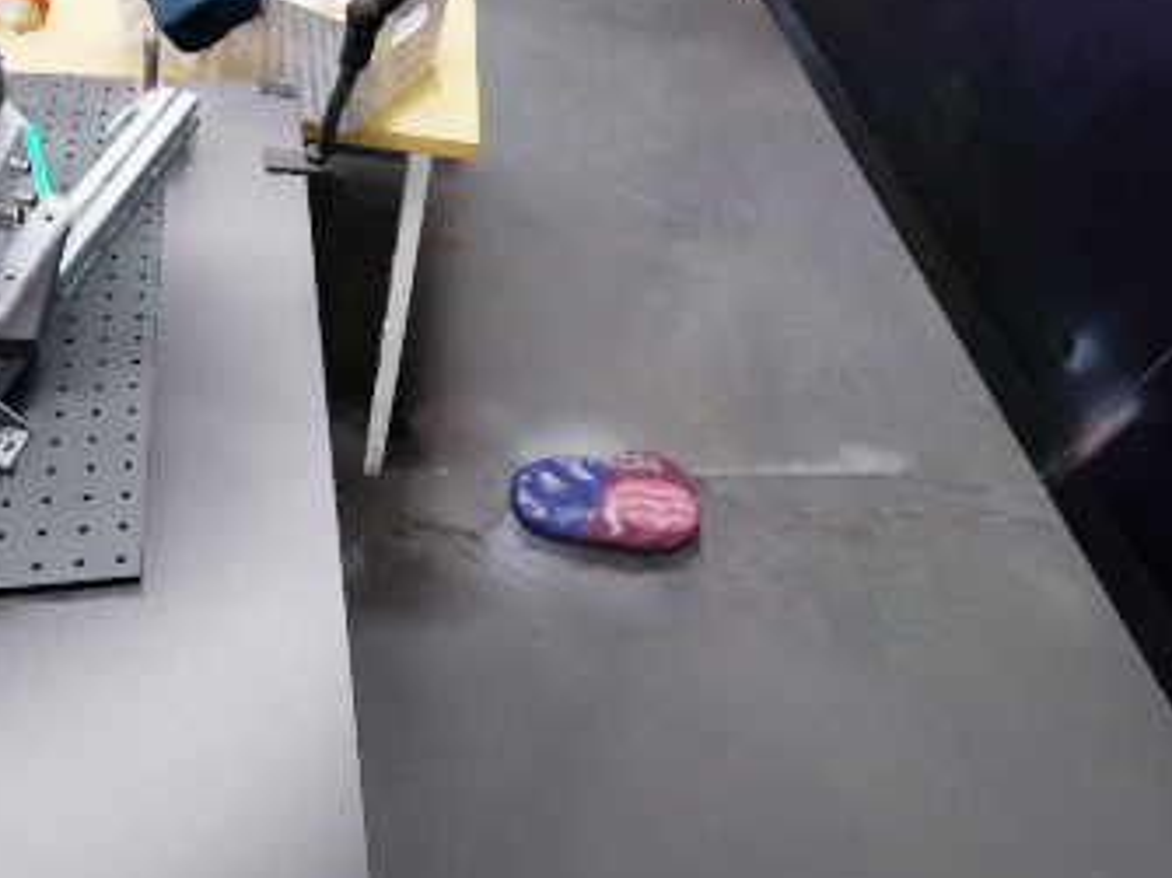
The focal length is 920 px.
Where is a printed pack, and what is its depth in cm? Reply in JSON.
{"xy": [627, 501], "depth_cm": 167.7}
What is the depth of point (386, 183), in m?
2.406
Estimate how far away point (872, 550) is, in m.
1.783
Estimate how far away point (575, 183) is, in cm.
255.8
